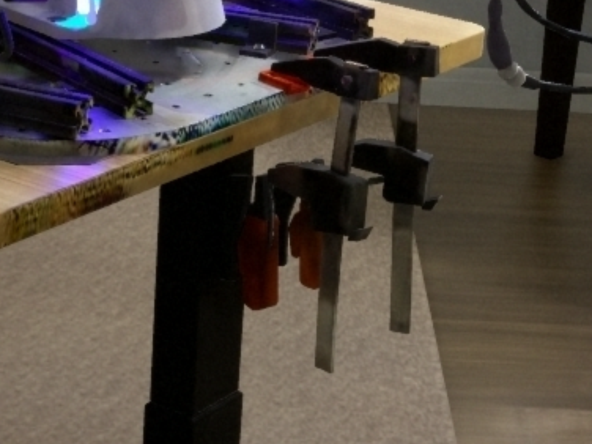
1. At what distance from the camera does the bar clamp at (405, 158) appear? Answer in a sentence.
The distance between the lens and the bar clamp at (405, 158) is 147cm.
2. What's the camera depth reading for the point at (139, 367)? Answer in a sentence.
Along the camera's viewing axis, the point at (139, 367) is 267cm out.
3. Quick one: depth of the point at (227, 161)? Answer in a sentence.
From the look of it, the point at (227, 161) is 147cm from the camera.
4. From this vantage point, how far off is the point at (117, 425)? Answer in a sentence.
The point at (117, 425) is at a depth of 250cm.
